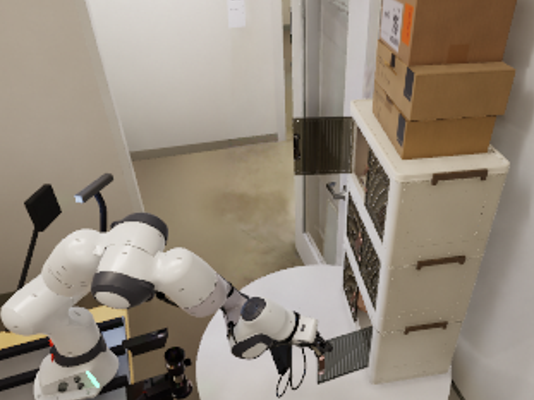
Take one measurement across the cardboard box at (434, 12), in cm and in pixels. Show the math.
Real span: about 31.6 cm
Opposite edges: (381, 12), (512, 12)
Span in pixels = 512 - 381 = 131 px
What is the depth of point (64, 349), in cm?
117.0
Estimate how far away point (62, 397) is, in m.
1.236
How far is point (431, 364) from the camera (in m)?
1.499
